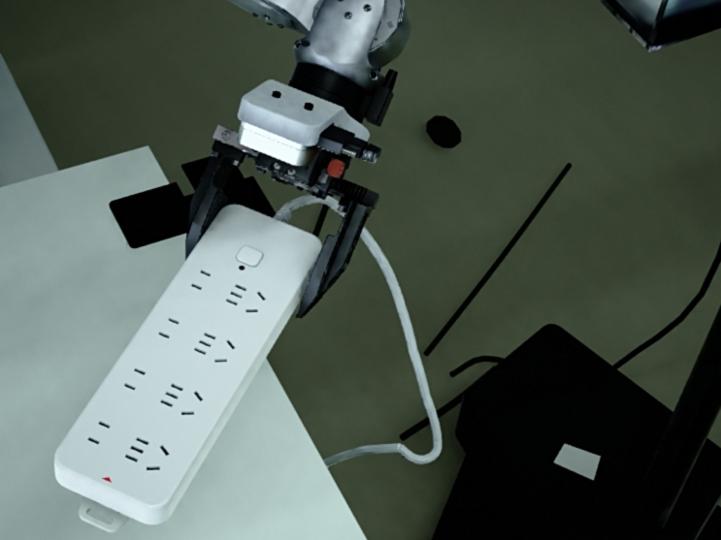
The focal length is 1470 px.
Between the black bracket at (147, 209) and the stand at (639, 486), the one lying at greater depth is the stand.
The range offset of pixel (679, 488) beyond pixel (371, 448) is 0.47m.
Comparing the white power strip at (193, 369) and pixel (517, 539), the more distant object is pixel (517, 539).
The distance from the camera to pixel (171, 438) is 0.79m.
